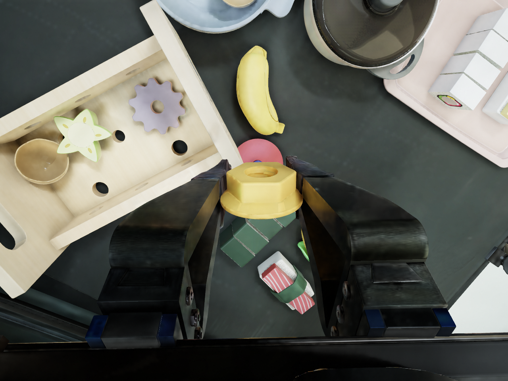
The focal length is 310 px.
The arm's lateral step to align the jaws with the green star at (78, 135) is 6 in to the left.
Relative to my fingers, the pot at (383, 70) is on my right.
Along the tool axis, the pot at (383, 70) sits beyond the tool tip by 7 in.
